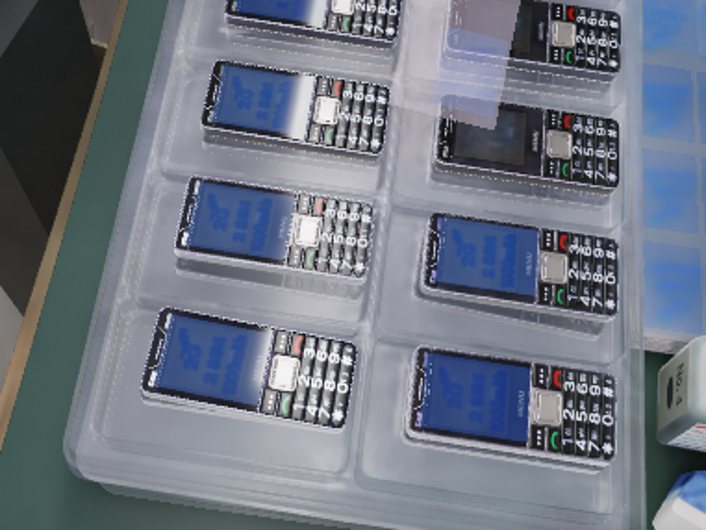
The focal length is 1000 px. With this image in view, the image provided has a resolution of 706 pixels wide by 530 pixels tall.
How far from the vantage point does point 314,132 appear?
24.71 inches

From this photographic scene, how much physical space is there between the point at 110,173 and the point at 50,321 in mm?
114

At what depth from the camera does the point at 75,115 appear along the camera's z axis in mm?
922

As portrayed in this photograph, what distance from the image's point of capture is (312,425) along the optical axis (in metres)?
0.567

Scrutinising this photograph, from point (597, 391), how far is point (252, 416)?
196 mm

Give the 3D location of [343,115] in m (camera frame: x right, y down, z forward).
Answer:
(-0.006, -0.095, 0.634)

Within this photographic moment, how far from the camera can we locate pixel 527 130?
641 millimetres

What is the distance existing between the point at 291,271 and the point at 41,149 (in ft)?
1.265

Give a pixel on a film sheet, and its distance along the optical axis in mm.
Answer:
(491, 6), 670 mm

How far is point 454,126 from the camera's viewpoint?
637mm

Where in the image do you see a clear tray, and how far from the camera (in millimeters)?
(277,469), 554 millimeters

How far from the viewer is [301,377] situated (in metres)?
0.574

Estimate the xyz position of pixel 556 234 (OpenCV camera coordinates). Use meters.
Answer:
(0.124, -0.019, 0.617)

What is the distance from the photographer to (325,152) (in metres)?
0.633

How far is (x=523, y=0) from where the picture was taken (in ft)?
2.216
